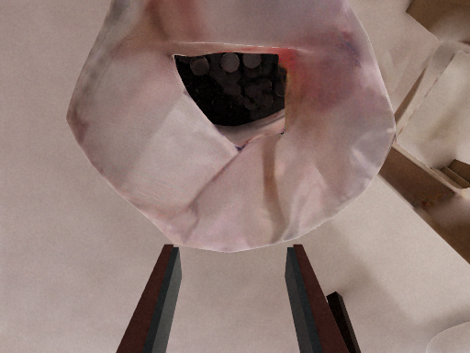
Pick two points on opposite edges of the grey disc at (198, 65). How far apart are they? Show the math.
Real size ~ 3.4 cm
Edge pixels: (190, 65), (209, 65)
Size in the image = 209 - 190 = 19 px
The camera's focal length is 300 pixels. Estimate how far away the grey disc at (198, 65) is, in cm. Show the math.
Distance from the camera = focal length * real size / size in the image = 300 * 3.4 / 19 = 53.7 cm
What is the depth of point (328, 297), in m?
1.11
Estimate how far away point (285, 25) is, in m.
0.33
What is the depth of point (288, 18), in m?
0.33
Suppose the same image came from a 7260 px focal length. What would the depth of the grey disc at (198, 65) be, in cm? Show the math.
Distance from the camera = focal length * real size / size in the image = 7260 * 3.4 / 19 = 1299.2 cm
